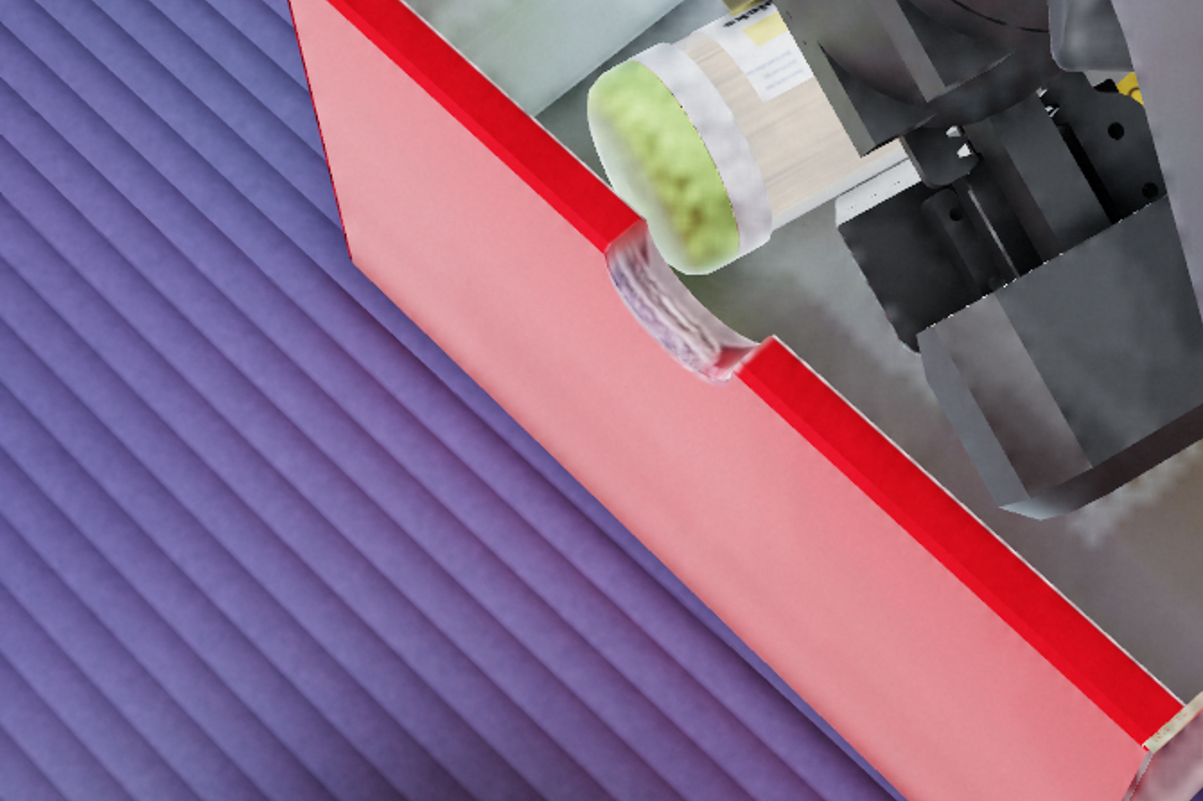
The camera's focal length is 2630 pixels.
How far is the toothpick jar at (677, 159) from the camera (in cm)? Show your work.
Physical size: about 4.4 cm
Endpoints: (625, 61), (731, 261)
Size in pixels = sqrt((731 - 625)^2 + (261 - 61)^2) = 226 px
Depth = focal length * physical size / size in pixels = 2630 * 4.4 / 226 = 51.2 cm
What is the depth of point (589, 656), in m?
0.504
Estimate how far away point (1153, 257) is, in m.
0.444
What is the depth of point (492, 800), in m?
0.489
